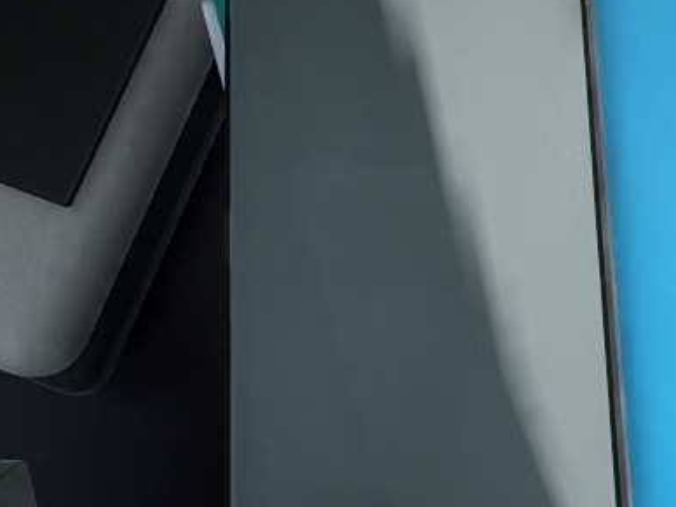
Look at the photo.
**Is the screen protector @ (356,314) set back farther from the camera than the spot at pixel (117,35)? Write 1 for yes and 0 for no.**
0

**From where this photo was taken, how far away is the spot at pixel (119,147)?**
The spot at pixel (119,147) sits about 810mm away.

**Estimate the camera's range to the dark grey phone @ (601,148).**
I'd say 182mm.

**From the camera's point of view, is the spot at pixel (148,363) more than 400mm away? Write 1 for yes and 0 for no.**
1

**The spot at pixel (138,39) and the spot at pixel (216,467): which is further from the camera?**
the spot at pixel (216,467)

**Depth reading at the spot at pixel (211,408)?**
It's roughly 974mm from the lens.

**Let me know the depth of the spot at pixel (131,408).**
Roughly 979mm from the viewpoint.

